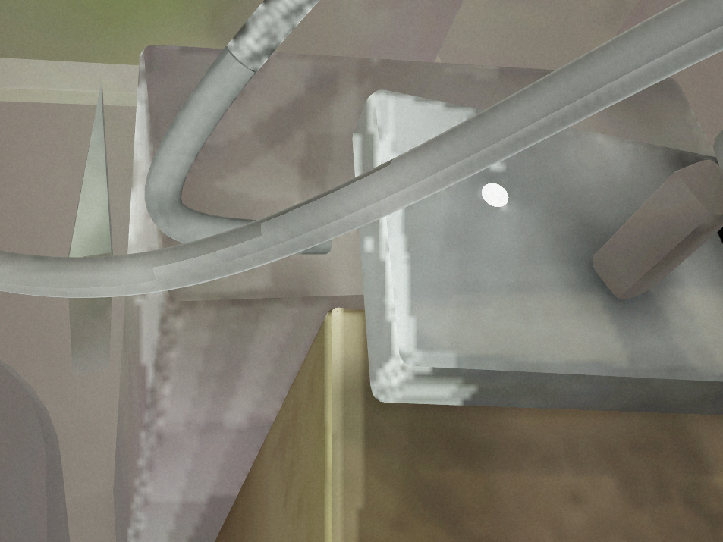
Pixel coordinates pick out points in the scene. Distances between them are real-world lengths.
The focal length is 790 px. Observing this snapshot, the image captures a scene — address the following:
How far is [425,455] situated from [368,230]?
0.210 feet

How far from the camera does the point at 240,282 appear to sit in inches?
8.66

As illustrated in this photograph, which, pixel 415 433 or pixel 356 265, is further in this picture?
pixel 356 265

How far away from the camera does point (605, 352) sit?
20.9 cm

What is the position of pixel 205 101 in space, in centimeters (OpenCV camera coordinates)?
(-3.7, -4.0, 18.8)

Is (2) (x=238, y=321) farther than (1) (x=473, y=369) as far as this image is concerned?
Yes

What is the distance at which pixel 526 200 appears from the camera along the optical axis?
231 millimetres

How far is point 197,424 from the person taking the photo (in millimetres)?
288

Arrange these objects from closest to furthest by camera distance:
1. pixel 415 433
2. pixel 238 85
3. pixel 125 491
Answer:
pixel 238 85 < pixel 415 433 < pixel 125 491

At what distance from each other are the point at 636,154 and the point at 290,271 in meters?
0.117

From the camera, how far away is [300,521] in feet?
0.732

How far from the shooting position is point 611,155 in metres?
0.252

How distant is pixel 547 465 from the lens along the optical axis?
21.6cm

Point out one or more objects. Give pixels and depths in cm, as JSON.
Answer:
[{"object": "cord", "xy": [268, 35], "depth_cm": 18.2}]

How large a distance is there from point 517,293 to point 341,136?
85mm

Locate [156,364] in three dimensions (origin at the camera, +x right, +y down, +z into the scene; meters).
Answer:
(-0.064, 0.029, 0.245)

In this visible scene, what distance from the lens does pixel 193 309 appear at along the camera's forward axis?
0.216 meters
